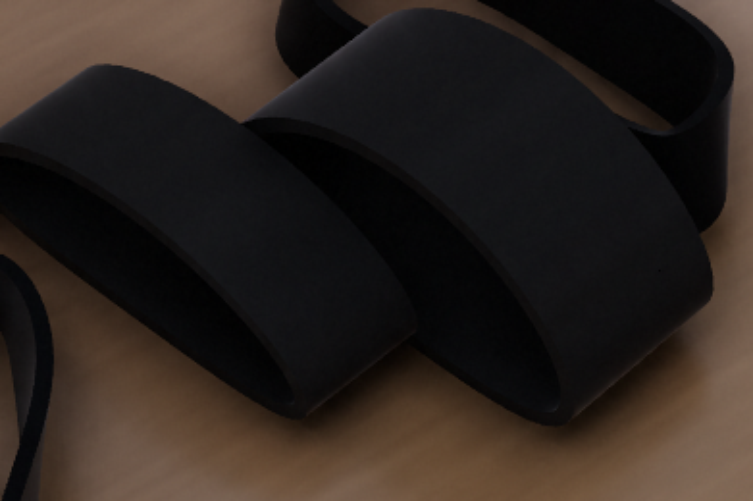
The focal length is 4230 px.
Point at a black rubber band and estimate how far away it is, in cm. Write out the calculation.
Position in the image: (257, 253)
Edge pixels: (140, 321), (269, 145)
Size in pixels = √((269 - 140)² + (321 - 145)²) = 218 px
Physical size ≈ 2.4 cm
Distance = focal length · physical size / size in pixels = 4230 · 2.4 / 218 = 46.6 cm
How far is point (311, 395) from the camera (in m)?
0.429
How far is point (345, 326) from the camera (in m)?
0.431
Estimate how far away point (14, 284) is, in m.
0.432
